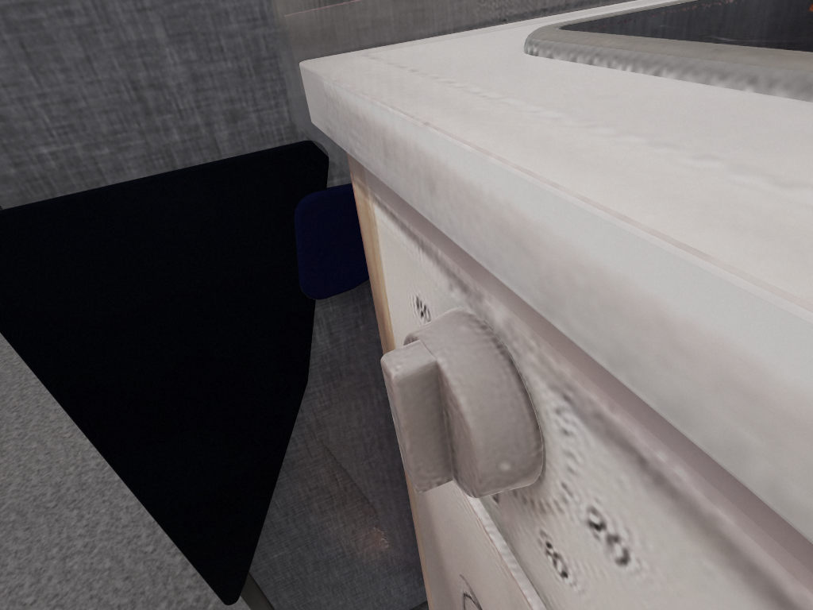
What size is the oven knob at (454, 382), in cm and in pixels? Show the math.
Real span ≈ 3.8 cm
Edge pixels: (438, 316), (483, 496)
Apparent span = √((483 - 438)² + (496 - 316)²) = 186 px
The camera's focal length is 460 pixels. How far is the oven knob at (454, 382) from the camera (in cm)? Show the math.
Distance = focal length · real span / apparent span = 460 · 3.8 / 186 = 9.4 cm
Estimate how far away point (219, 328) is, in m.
0.267
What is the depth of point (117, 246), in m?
0.222
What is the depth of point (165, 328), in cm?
25.4
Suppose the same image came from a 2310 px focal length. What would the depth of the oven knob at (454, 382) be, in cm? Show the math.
Distance = focal length · real span / apparent span = 2310 · 3.8 / 186 = 47.2 cm
